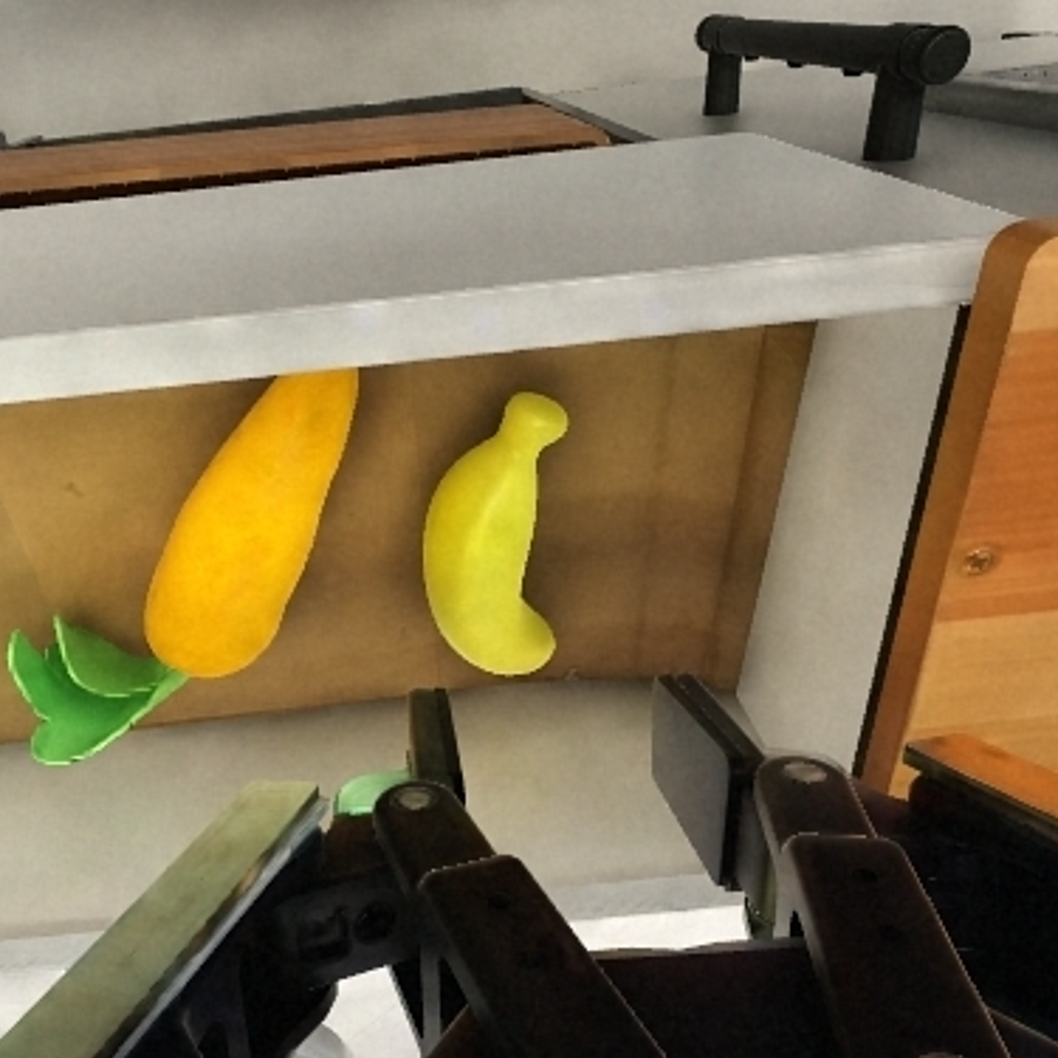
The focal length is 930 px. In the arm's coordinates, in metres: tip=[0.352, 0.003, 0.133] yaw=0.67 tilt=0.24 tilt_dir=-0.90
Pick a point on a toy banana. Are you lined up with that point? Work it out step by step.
Toy banana: at (469, 495)
Where the gripper would land: (490, 516)
Error right in the picture ≈ -0.005 m
Error up in the picture ≈ 0.004 m
Picture right, in the arm's axes = (cos(yaw), sin(yaw)) = (cos(0.67), sin(0.67)) = (0.784, 0.621)
Picture up, in the arm's axes = (-sin(yaw), cos(yaw)) = (-0.621, 0.784)
Move = error right × picture right + error up × picture up = -0.005 × (0.784, 0.621) + 0.004 × (-0.621, 0.784) = (-0.006, 0.000) m
Goal = tip + move = (0.352, 0.003) + (-0.006, 0.000) = (0.346, 0.003) m
Distance to move = √((-0.006)² + 0.000²) = 0.006 m
Lined up (within 0.02 m)? 0.006 < 0.02, so yes
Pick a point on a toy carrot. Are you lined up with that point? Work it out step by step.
Toy carrot: at (213, 557)
Where the gripper would land: (490, 516)
Error right in the picture ≈ -0.072 m
Error up in the picture ≈ -0.003 m
Picture right, in the arm's axes = (cos(yaw), sin(yaw)) = (cos(0.67), sin(0.67)) = (0.784, 0.621)
Picture up, in the arm's axes = (-sin(yaw), cos(yaw)) = (-0.621, 0.784)
Move = error right × picture right + error up × picture up = -0.072 × (0.784, 0.621) + (-0.003) × (-0.621, 0.784) = (-0.055, -0.047) m
Goal = tip + move = (0.352, 0.003) + (-0.055, -0.047) = (0.297, -0.044) m
Distance to move = √((-0.055)² + (-0.047)²) = 0.072 m
Lined up (within 0.02 m)? 0.072 ≥ 0.02, so no
